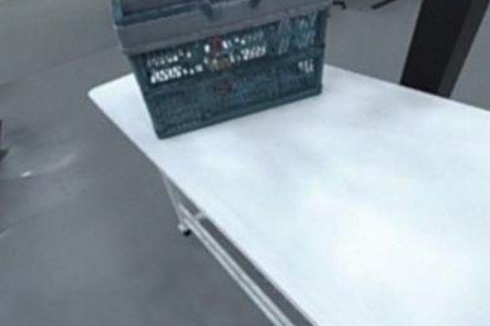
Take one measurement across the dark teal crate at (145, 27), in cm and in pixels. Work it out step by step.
True size ≈ 42.6 cm
Edge pixels: (131, 68), (326, 29)
Size in pixels = √((326 - 131)² + (68 - 29)²) = 199 px
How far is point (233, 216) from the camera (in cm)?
47.8
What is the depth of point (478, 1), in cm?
89.6
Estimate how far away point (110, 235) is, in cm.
152.1
